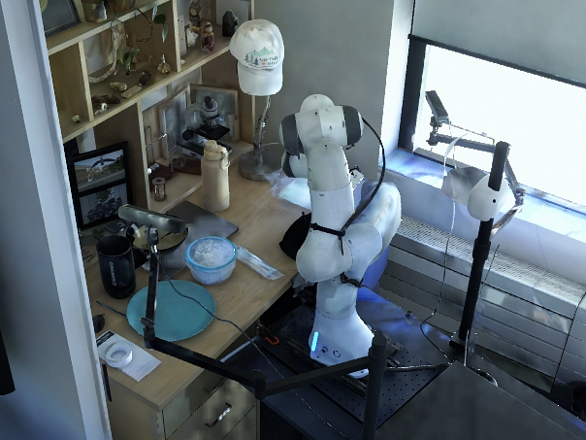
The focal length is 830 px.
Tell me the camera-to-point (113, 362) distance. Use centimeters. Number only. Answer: 232
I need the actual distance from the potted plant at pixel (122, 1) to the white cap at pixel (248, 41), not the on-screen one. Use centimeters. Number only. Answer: 47
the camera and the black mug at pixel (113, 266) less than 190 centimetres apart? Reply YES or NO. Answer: NO
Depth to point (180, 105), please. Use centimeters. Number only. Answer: 317
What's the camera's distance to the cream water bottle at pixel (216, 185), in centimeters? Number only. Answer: 287
